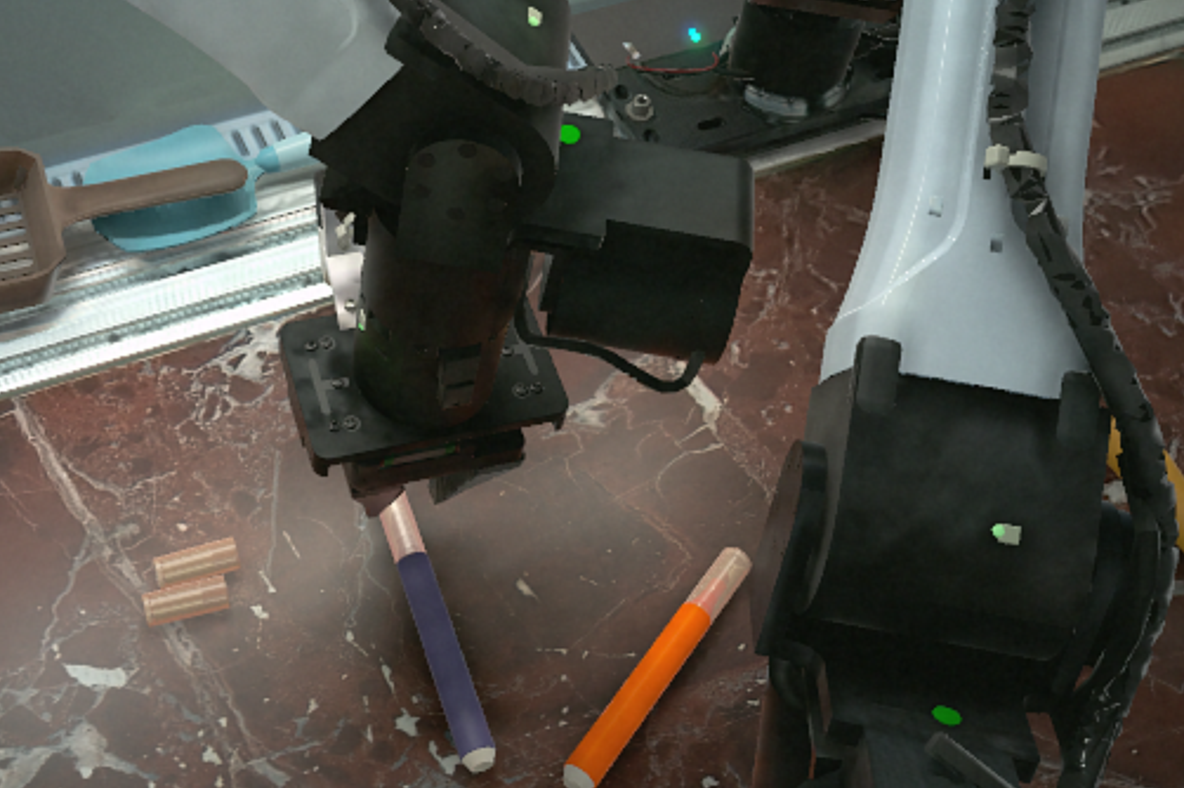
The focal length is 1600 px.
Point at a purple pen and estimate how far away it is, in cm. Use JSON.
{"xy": [413, 572], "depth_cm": 69.6}
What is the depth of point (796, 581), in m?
0.424
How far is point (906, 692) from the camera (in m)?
0.419
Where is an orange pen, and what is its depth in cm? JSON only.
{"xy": [692, 616], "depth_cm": 68.9}
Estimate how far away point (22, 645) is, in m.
0.683
